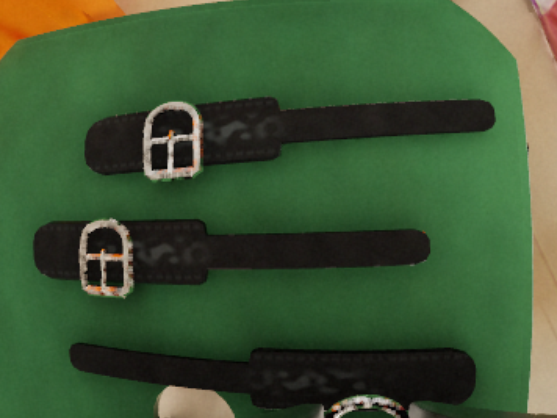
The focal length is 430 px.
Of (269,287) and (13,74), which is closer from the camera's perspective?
(269,287)

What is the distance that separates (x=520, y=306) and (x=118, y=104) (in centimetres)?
13.9

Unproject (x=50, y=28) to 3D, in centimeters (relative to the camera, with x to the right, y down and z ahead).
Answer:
(-19.5, -14.5, 30.3)

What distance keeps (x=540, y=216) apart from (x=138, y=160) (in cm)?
38.0

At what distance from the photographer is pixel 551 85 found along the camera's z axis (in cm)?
36.6

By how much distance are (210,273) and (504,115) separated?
0.323 ft

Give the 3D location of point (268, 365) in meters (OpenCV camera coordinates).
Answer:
(-0.004, 0.044, 0.115)

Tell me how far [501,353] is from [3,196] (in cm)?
17.5

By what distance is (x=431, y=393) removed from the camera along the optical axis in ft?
0.352

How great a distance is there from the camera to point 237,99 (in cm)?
12.5

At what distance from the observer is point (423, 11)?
11.7 cm

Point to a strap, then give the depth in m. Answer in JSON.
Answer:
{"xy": [241, 136], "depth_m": 0.120}

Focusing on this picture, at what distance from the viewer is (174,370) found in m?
0.120

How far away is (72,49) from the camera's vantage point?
13.6cm

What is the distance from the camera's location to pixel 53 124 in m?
0.135

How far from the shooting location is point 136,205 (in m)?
0.128
